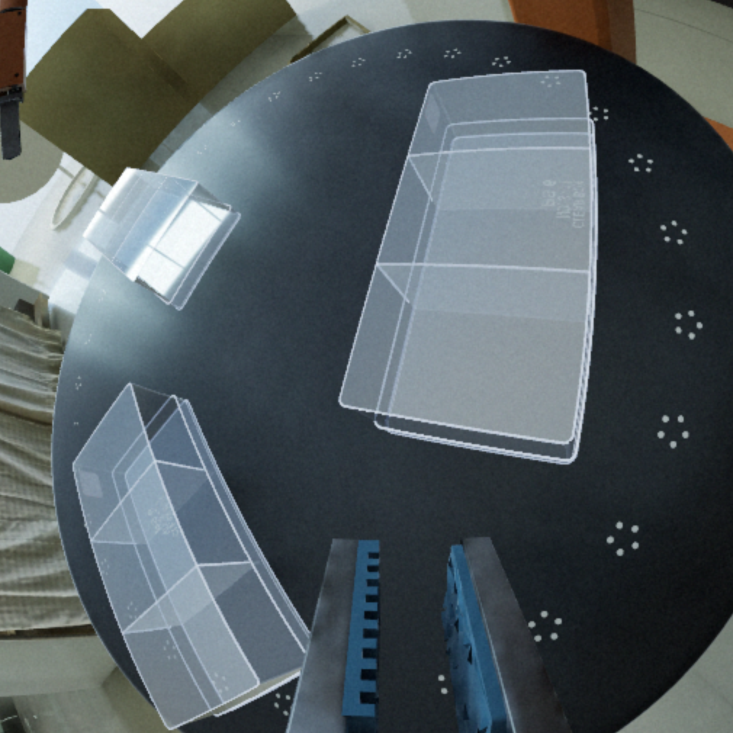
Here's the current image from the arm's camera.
[INFO] farthest of point (449,54) and point (394,591): point (449,54)
[INFO] the clear plastic box located at (468,240) z distance from camera: 18 cm
[INFO] camera range to point (550,533): 17 cm
